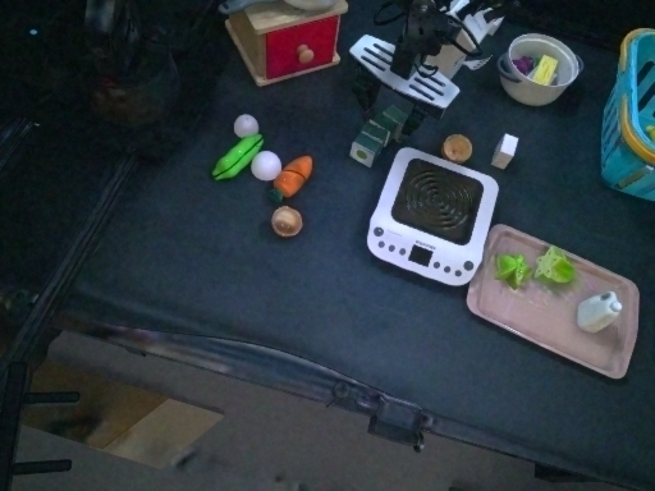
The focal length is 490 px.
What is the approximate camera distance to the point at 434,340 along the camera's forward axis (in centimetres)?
62.7

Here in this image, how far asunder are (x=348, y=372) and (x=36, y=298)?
1.248 feet

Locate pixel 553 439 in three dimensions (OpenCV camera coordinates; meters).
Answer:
(0.270, 0.232, 0.588)

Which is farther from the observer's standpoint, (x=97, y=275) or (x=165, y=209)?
(x=165, y=209)

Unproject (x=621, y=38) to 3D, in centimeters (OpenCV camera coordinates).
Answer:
(53.7, -37.8, 89.9)

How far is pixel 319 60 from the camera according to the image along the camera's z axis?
790mm

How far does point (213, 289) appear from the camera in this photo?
62.6cm

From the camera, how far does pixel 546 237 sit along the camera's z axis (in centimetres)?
71.3

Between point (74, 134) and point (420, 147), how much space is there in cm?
49.9

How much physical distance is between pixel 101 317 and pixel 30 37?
0.41 meters

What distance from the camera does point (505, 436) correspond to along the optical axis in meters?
0.58

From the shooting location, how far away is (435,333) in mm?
631

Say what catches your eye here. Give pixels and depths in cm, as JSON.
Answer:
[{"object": "white toy induction cooker", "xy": [454, 221], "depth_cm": 66.8}, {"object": "green sushi slice", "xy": [389, 124], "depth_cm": 72.8}, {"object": "white round container", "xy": [531, 90], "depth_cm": 78.6}, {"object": "teal basket", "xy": [635, 54], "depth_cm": 70.9}]

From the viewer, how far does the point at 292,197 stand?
0.70 metres

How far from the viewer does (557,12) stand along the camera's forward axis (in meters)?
0.91

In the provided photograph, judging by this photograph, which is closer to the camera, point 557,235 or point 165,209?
point 165,209

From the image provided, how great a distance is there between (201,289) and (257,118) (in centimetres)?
28.8

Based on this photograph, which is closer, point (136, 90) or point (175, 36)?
point (136, 90)
